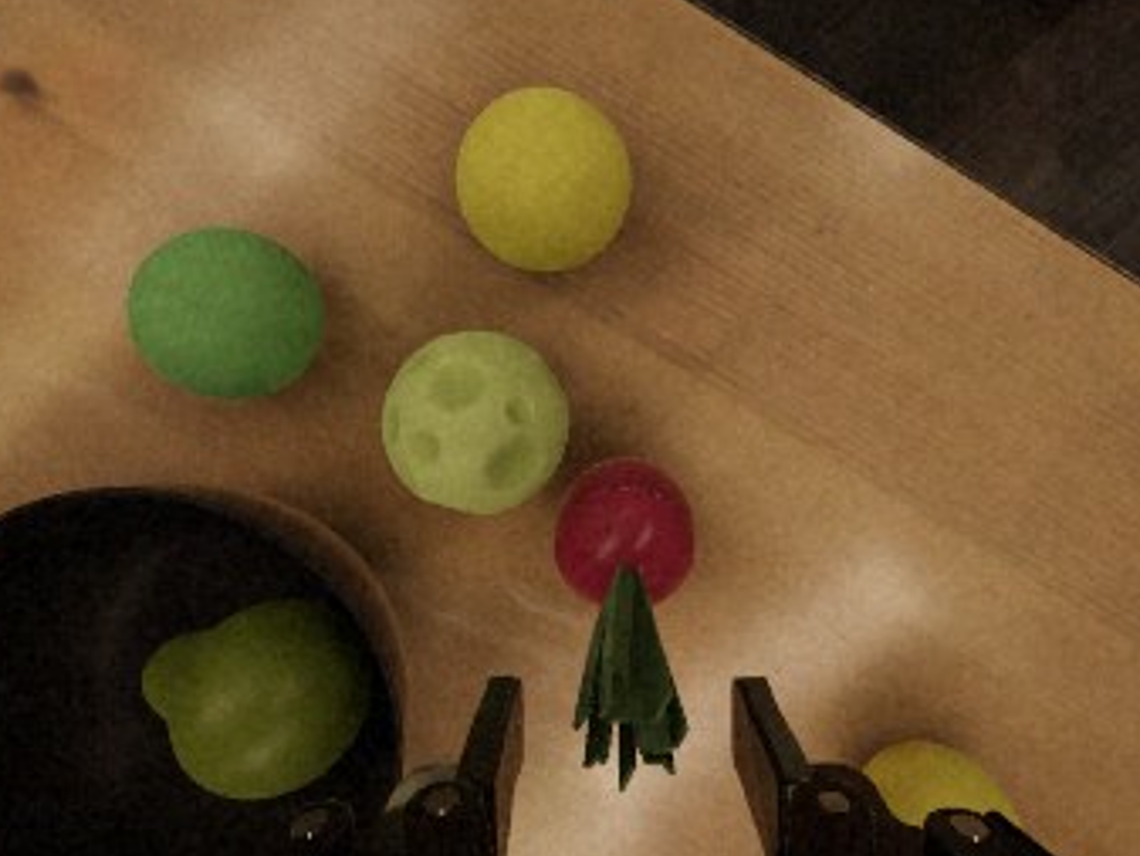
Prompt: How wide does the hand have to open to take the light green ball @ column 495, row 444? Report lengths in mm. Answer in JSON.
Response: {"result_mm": 61}

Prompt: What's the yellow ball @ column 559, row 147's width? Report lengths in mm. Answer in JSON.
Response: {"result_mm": 57}

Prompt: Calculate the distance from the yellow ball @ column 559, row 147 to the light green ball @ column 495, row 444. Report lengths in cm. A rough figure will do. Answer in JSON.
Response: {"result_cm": 9}

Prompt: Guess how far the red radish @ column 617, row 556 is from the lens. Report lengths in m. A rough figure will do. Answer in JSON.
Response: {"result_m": 0.20}

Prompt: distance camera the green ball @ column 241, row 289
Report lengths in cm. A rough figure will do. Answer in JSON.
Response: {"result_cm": 20}

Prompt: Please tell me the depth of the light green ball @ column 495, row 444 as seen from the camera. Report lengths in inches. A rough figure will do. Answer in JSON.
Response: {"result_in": 8}

